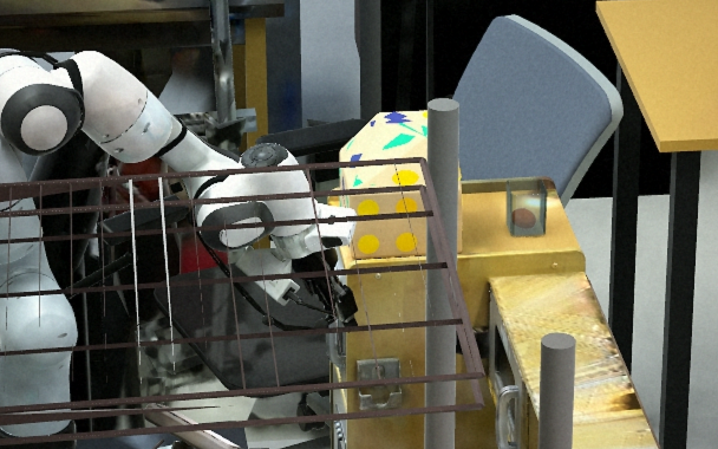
Q: What's the z-distance of the translucent cup seen at [534, 215] from the camera in metres?
A: 4.65 m
Q: How far off is the spot at pixel [548, 118] from the translucent cup seen at [534, 215] in metres?
A: 0.92 m
Q: Distance to the spot at pixel [326, 364] exceeds distance to the spot at pixel [543, 256] by how much in metres?
A: 0.80 m
Q: depth check: the spot at pixel [174, 186] beyond the spot at pixel [548, 118]?
A: No
Q: With the spot at pixel [313, 343] as zero, what's the depth of the spot at pixel [141, 31] in metres?
A: 0.90 m
Q: What distance separates the spot at pixel [300, 207] from the camera in metres?
A: 4.31 m
